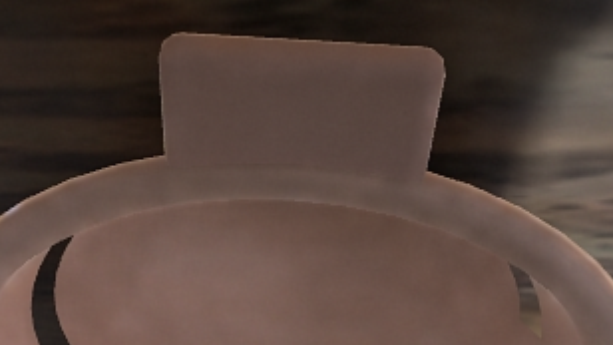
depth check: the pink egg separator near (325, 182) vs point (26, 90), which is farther Point (26, 90)
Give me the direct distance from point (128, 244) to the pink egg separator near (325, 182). About 1.2 in
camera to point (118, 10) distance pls About 3.2 in
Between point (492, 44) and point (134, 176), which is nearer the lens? Point (134, 176)
